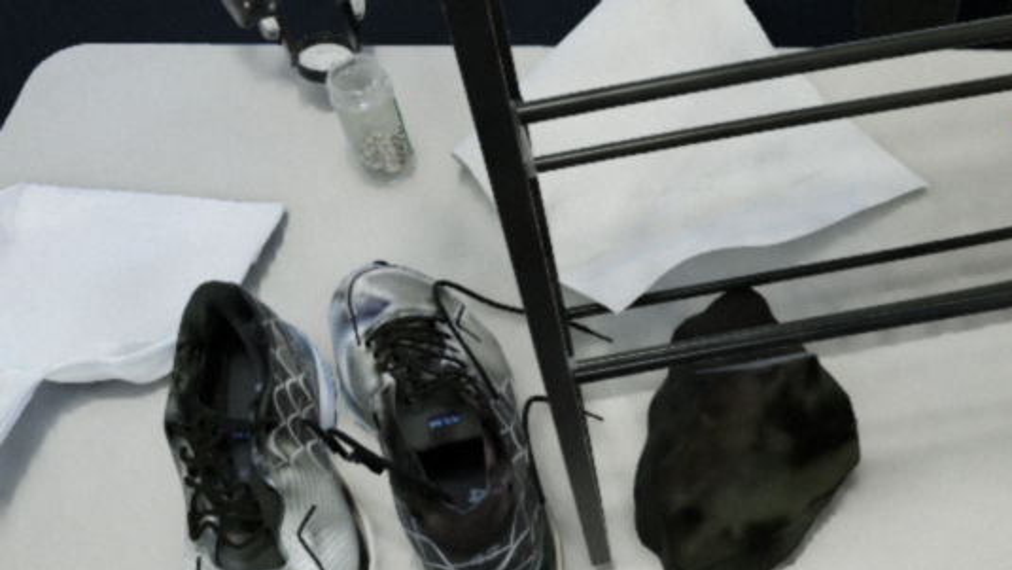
The small clear jar — how wide is it in reality? [cm] Tell me briefly.
=> Somewhere near 4.7 centimetres.
Checking: how far is the black wire rack from my camera right now? [cm] Tell me briefly.
=> Looks like 42.3 centimetres.
Along the viewing direction, how far away is the running shoe at column 388, row 360? [cm] Tell me briefly.
=> Somewhere near 73.2 centimetres.
What is the length of the small clear jar at its widest or tallest, whichever is longer? [cm] Answer in a sentence.
=> I'd guess 10.5 centimetres.
